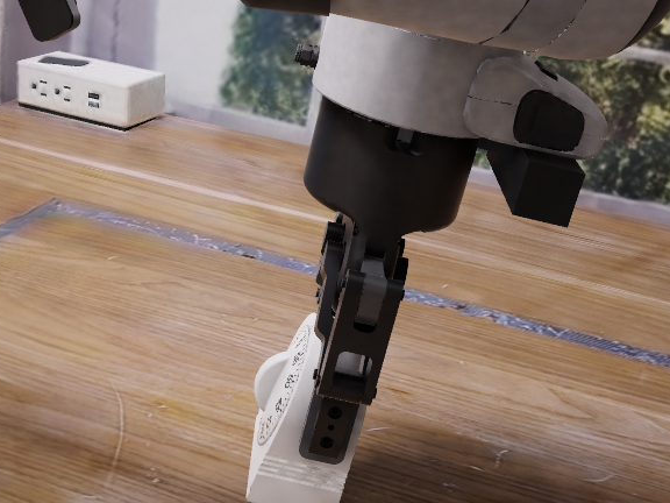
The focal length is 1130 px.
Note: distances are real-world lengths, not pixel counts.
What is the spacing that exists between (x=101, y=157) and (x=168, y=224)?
0.169 meters

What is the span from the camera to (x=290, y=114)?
3.785 feet

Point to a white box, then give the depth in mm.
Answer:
(98,101), 1132 mm

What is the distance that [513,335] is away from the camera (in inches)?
31.13

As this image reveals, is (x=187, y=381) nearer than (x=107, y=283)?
Yes

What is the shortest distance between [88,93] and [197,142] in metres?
0.123

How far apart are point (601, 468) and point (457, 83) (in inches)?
11.09

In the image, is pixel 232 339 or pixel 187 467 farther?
pixel 232 339

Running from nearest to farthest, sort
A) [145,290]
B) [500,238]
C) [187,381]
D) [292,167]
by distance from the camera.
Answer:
1. [187,381]
2. [145,290]
3. [500,238]
4. [292,167]

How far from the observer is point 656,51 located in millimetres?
982

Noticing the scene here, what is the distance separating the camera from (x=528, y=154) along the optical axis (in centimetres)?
49.1

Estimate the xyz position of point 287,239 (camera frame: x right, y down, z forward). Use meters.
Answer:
(-0.038, -0.010, 0.916)

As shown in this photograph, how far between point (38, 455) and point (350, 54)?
0.958ft

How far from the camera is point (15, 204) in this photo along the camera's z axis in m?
0.938

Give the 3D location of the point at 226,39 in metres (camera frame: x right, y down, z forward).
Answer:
(-0.113, -0.220, 1.168)

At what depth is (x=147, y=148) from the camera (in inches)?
42.97

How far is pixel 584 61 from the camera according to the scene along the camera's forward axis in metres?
1.010

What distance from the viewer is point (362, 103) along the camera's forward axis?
0.478m
